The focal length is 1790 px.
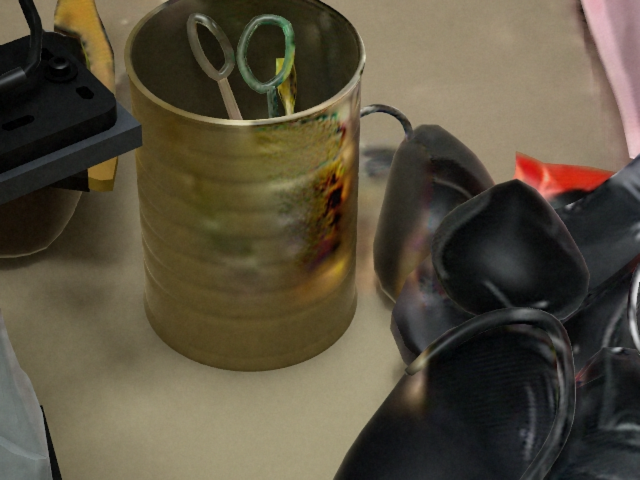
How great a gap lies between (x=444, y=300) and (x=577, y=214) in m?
0.095

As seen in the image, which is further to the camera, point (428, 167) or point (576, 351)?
point (428, 167)

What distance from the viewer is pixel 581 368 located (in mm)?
904

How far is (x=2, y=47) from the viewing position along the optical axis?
0.817 m

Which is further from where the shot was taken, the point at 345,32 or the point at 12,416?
the point at 345,32

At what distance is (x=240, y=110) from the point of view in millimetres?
992

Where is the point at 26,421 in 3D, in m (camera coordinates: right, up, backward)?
(-0.073, -0.045, -0.448)

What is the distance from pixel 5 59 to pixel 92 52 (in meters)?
0.189

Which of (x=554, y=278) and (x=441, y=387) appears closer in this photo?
(x=441, y=387)

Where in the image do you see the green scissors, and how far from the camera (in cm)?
[262,19], 93.9 cm

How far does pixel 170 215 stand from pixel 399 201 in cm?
13.0

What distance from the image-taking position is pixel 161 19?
0.928 meters

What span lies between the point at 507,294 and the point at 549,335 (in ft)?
0.191

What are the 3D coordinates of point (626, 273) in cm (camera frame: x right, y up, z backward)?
(16.1, -1.8, -94.2)

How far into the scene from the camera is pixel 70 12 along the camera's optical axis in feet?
3.314

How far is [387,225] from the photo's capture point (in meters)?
0.967

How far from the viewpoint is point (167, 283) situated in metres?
0.946

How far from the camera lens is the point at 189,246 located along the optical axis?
0.915 metres
